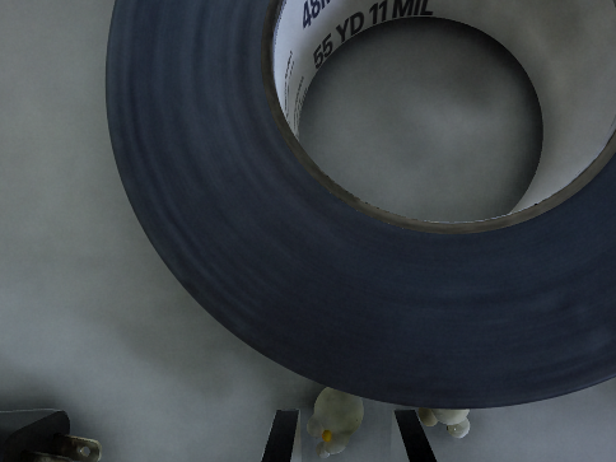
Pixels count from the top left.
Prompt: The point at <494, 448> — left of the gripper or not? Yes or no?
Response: No

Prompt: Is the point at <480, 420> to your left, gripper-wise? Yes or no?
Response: No

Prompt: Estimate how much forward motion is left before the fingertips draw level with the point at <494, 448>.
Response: About 1.2 cm

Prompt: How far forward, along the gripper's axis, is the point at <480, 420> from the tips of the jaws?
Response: About 1.3 cm

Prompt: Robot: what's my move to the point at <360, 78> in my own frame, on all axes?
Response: Right by 0.6 cm, then up by 10.9 cm, then forward by 3.5 cm

